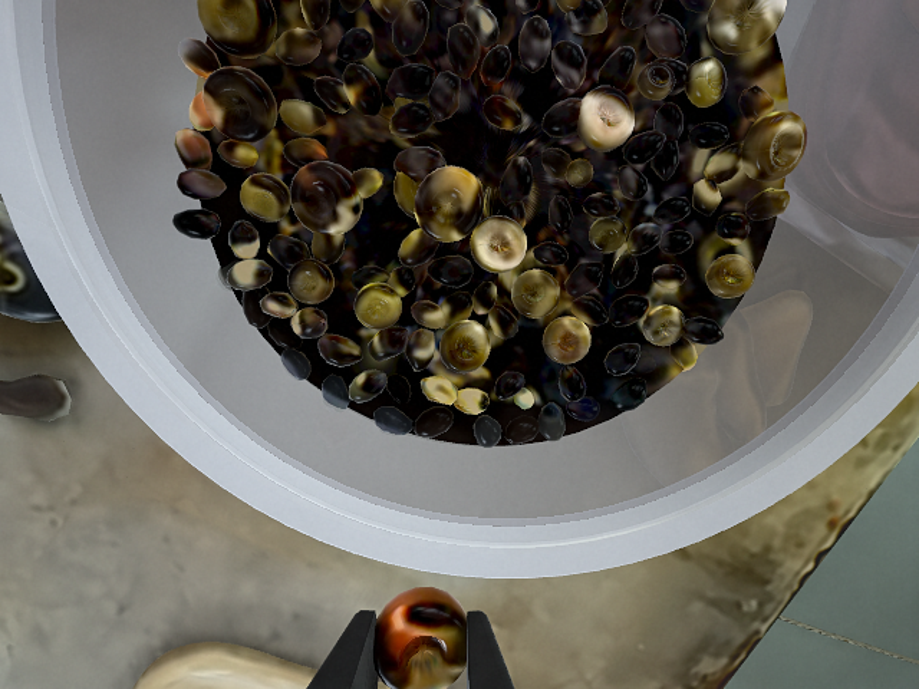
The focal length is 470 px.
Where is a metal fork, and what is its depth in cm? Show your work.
Location: (40, 388)
Edge pixels: (37, 375), (37, 418)
Apparent size = 418 - 375 = 43 px
Real size ≈ 1.8 cm
Distance = focal length × real size / apparent size = 470 × 1.8 / 43 = 19.7 cm
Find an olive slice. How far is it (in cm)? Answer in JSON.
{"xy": [701, 88], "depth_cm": 11.9}
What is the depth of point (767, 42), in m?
0.13
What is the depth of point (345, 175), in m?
0.12
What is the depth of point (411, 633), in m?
0.08
